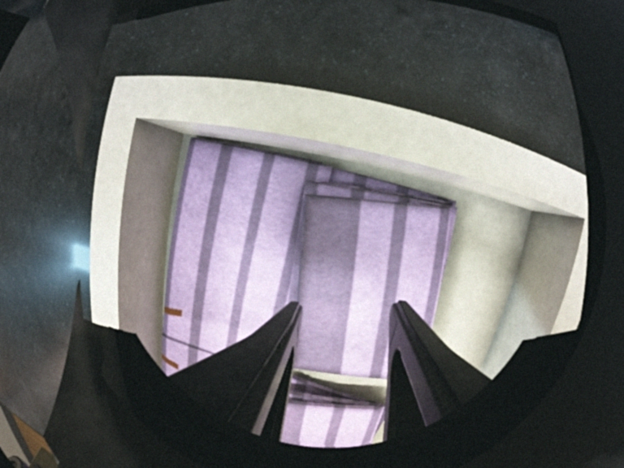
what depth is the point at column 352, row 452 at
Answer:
1.4 cm.
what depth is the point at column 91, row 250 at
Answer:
13.8 cm.
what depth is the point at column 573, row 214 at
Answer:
11.8 cm.
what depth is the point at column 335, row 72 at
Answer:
17.2 cm.
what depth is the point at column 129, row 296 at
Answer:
15.3 cm.
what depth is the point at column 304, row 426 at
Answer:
18.4 cm.
